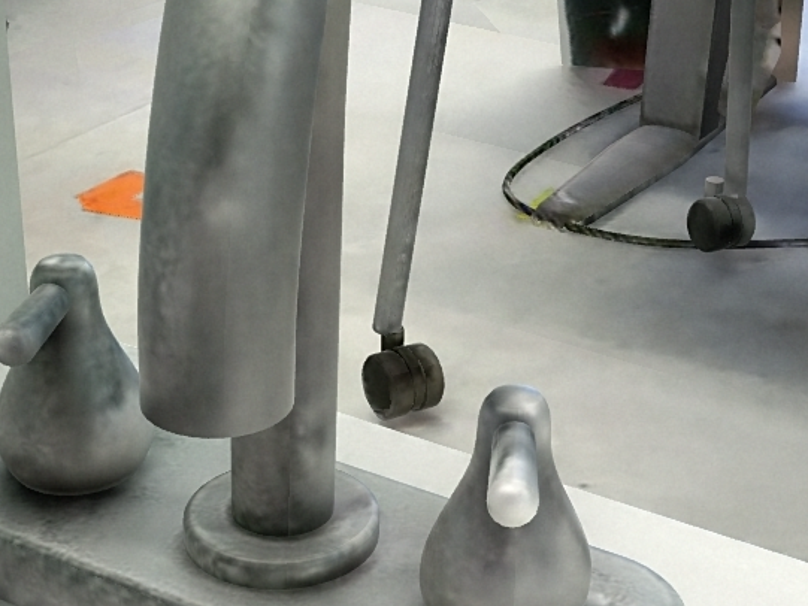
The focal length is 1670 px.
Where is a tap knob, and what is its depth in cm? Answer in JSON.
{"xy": [51, 409], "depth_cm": 31.6}
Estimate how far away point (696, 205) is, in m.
1.590
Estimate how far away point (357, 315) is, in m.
1.467
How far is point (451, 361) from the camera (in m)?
1.398
